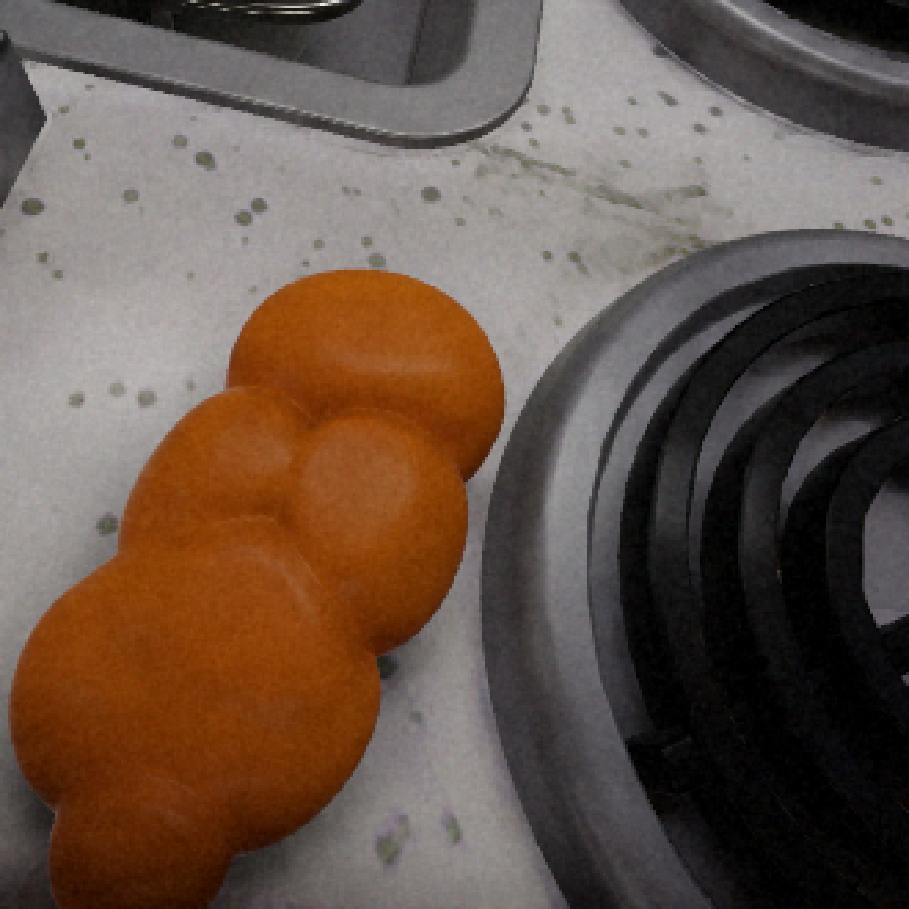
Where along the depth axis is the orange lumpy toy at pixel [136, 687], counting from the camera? 69 mm
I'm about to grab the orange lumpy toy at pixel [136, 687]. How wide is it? 34 mm
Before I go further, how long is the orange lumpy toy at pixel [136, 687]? 75 mm
